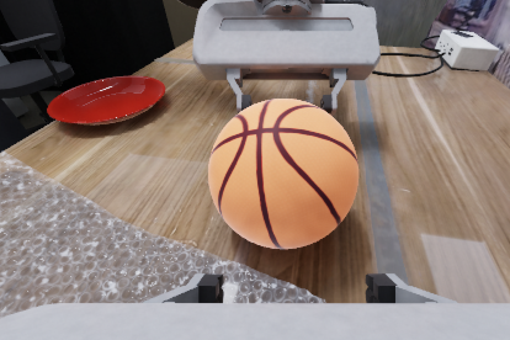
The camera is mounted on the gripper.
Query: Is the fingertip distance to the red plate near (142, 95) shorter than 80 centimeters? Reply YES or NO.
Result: YES
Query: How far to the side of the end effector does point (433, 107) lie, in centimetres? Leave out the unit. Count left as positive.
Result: -24.4
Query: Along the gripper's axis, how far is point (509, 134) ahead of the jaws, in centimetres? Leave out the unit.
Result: 20.8
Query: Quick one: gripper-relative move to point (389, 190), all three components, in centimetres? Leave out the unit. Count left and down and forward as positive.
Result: -11.1, -4.3, 12.8
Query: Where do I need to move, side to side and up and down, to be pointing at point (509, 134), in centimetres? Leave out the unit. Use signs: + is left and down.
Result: -31.4, -11.4
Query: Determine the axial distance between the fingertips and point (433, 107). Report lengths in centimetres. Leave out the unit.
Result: 26.7
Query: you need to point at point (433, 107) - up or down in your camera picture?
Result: up
